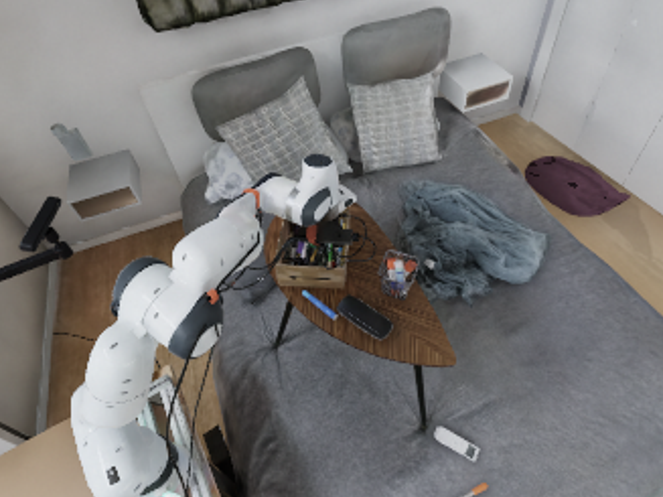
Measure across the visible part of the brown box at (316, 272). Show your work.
Real span: about 20.3 cm
Endpoints: (276, 272), (346, 272)
Apparent span = 346 - 276 = 70 px
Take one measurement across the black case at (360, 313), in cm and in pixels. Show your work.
Real span: about 15.6 cm
Endpoints: (341, 301), (389, 333)
Apparent span = sqrt((389 - 341)^2 + (333 - 301)^2) = 58 px
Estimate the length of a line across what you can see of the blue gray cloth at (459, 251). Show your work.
Real span: about 58.0 cm
Endpoints: (395, 214), (515, 283)
Apparent span = sqrt((515 - 395)^2 + (283 - 214)^2) = 138 px
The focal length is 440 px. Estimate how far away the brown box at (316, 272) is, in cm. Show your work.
Distance from the camera = focal length * real span / apparent span = 440 * 20.3 / 70 = 127.6 cm
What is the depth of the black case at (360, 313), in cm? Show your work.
Distance from the camera = focal length * real span / apparent span = 440 * 15.6 / 58 = 118.3 cm
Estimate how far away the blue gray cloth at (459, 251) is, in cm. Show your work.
Distance from the camera = focal length * real span / apparent span = 440 * 58.0 / 138 = 184.9 cm
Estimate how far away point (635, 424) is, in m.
1.38
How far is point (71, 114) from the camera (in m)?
2.13
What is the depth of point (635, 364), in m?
1.51
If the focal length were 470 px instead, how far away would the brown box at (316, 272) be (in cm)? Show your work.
Distance from the camera = focal length * real span / apparent span = 470 * 20.3 / 70 = 136.3 cm
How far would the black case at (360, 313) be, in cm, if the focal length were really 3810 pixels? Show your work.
Distance from the camera = focal length * real span / apparent span = 3810 * 15.6 / 58 = 1024.8 cm
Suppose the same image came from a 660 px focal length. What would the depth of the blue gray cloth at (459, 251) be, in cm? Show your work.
Distance from the camera = focal length * real span / apparent span = 660 * 58.0 / 138 = 277.4 cm
